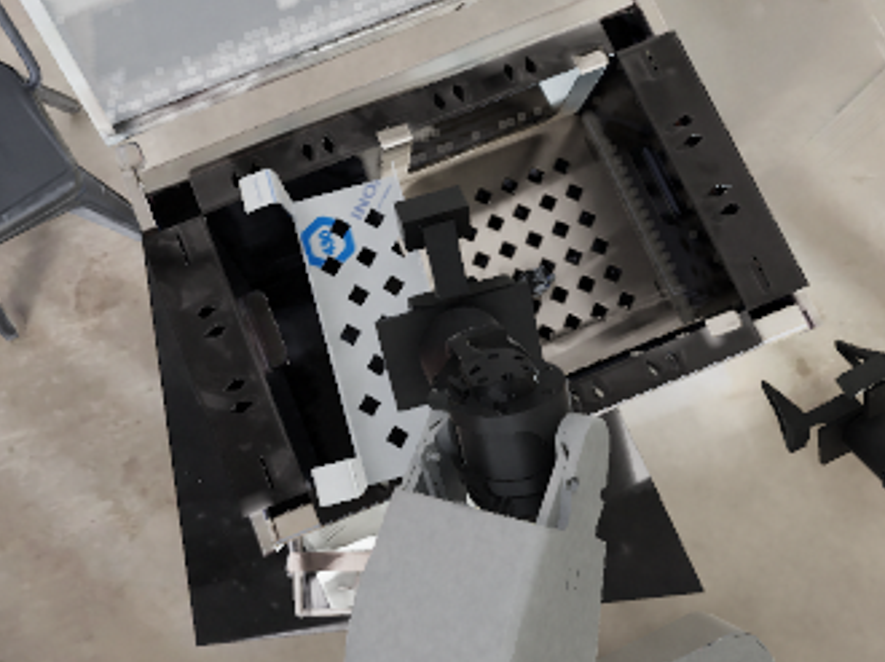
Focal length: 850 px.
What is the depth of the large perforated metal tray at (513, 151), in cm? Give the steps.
Physical size ≈ 24.1 cm
Edges: (501, 136), (590, 363)
Size in the image = √((590 - 501)² + (363 - 136)²) = 244 px
Distance = focal length · physical size / size in the image = 850 · 24.1 / 244 = 84.0 cm
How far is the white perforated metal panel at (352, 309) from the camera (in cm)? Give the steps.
Physical size ≈ 22.9 cm
Edges: (324, 195), (395, 476)
Size in the image = √((395 - 324)² + (476 - 195)²) = 290 px
Distance = focal length · physical size / size in the image = 850 · 22.9 / 290 = 67.1 cm
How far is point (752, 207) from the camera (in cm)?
71.9
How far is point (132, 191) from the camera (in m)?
0.745
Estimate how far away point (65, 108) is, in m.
1.861
